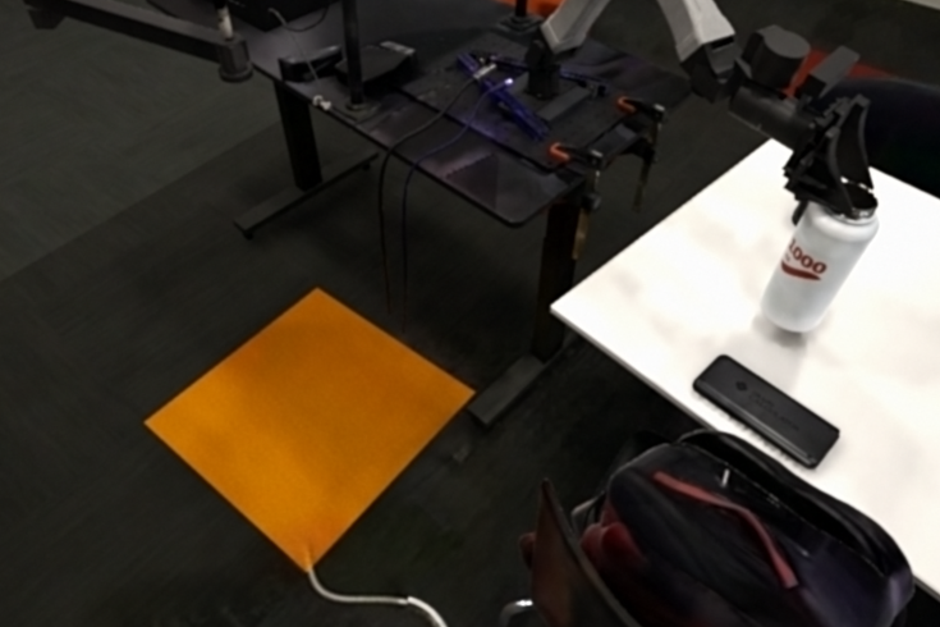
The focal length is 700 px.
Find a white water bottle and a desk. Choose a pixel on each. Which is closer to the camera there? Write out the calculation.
White water bottle: at (805, 269), depth ≈ 96.5 cm
Desk: at (416, 19), depth ≈ 165.0 cm
Comparison: 96.5 < 165.0
Closer: white water bottle
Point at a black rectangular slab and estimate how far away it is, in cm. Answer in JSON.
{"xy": [741, 404], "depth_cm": 98.9}
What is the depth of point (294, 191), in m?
2.34
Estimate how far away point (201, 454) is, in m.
1.75
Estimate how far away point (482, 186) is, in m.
1.23
